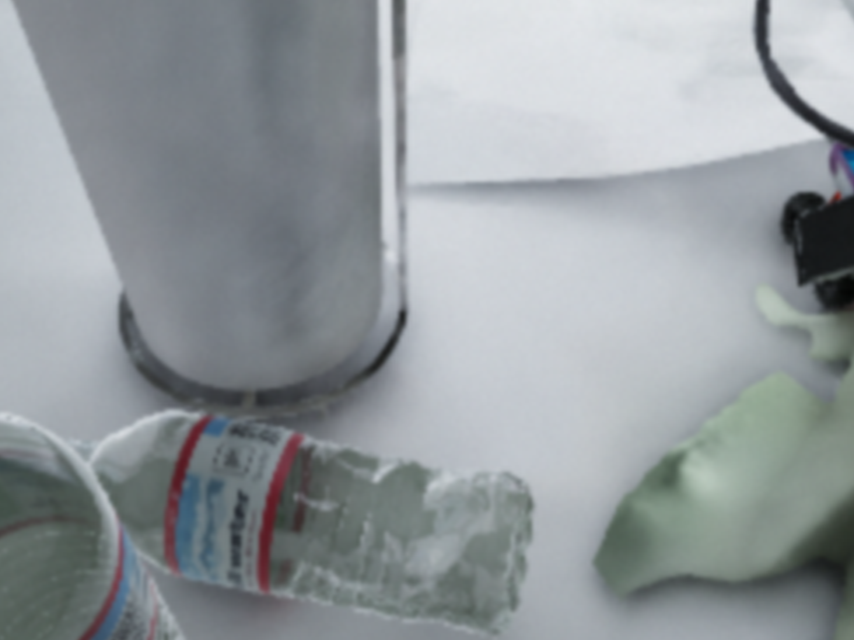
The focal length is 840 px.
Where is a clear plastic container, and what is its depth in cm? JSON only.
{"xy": [411, 568], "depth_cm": 29.9}
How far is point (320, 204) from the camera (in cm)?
29.8
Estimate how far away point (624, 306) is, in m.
0.41
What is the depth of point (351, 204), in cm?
31.2
